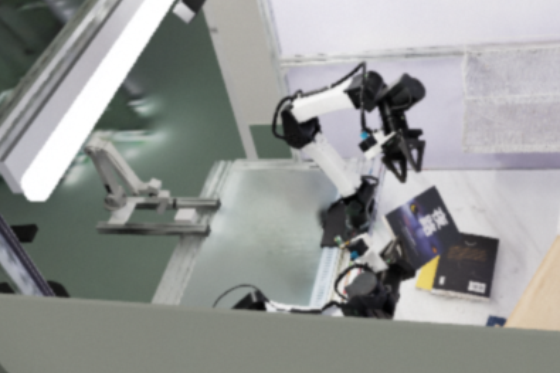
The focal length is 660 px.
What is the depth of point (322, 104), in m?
1.669
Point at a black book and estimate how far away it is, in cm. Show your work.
Position in the image: (469, 263)
Edges: (438, 261), (494, 271)
Span in pixels = sqrt((494 - 438)**2 + (271 - 261)**2) = 57 px
Physical span ~ 14.4 cm
Depth = focal length * physical span / span in pixels = 660 * 14.4 / 57 = 166.7 cm
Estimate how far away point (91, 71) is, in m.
1.080
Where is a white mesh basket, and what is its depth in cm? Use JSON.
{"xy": [552, 92], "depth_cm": 173.9}
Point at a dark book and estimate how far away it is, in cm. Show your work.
Position in the image: (420, 229)
Edges: (406, 201), (439, 255)
Span in pixels = sqrt((439 - 406)**2 + (255 - 201)**2) = 63 px
Physical span ~ 14.6 cm
Depth = focal length * physical span / span in pixels = 660 * 14.6 / 63 = 153.0 cm
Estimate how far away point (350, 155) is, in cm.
219.9
